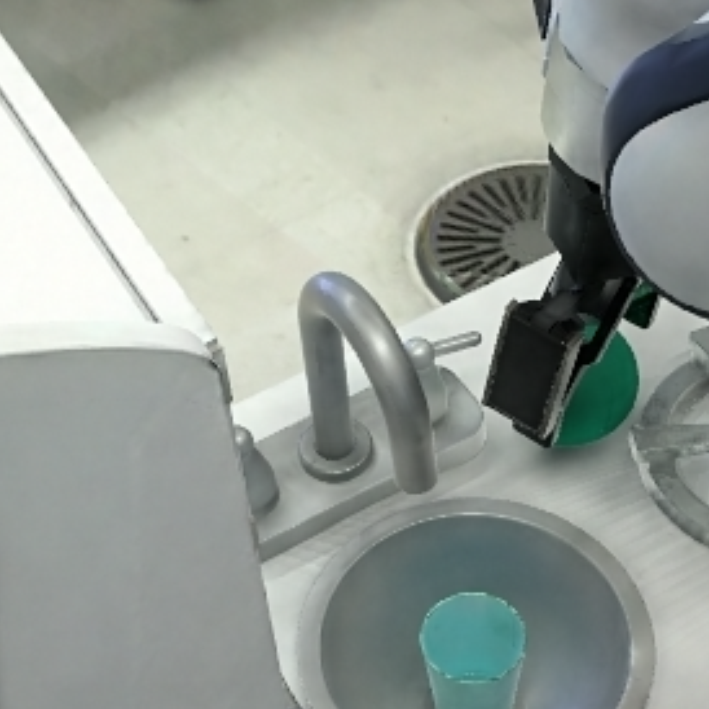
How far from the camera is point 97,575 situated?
0.353 m

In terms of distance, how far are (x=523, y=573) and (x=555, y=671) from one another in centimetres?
5.1

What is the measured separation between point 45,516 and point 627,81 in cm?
23.2

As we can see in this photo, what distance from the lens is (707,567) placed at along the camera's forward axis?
28.99 inches

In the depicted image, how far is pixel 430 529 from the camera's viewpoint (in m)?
0.765

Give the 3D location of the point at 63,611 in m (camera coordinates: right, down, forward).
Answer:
(-0.068, 0.060, 0.355)

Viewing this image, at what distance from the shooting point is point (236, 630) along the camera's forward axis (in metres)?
0.399

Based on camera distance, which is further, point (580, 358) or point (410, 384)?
point (580, 358)

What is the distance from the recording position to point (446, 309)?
85.8cm

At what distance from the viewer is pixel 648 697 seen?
69.0cm

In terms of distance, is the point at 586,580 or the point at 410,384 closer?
the point at 410,384

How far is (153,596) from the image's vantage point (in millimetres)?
370

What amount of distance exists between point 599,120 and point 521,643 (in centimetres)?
25.8

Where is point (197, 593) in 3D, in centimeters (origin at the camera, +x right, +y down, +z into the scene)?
(-3.9, 6.0, 37.9)

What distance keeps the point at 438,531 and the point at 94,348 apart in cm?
48.1

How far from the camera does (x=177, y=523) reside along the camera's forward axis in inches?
14.00

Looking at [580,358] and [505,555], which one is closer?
[580,358]
